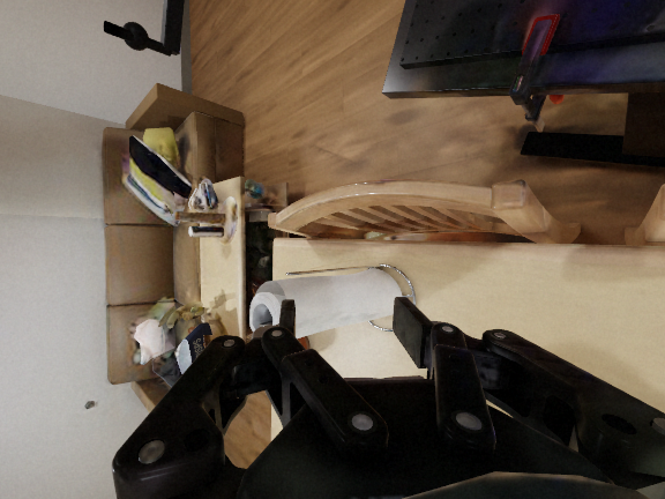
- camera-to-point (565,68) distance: 376mm
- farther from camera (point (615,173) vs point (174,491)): point (615,173)
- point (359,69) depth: 1487mm
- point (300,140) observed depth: 1777mm
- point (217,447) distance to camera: 66mm
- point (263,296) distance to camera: 358mm
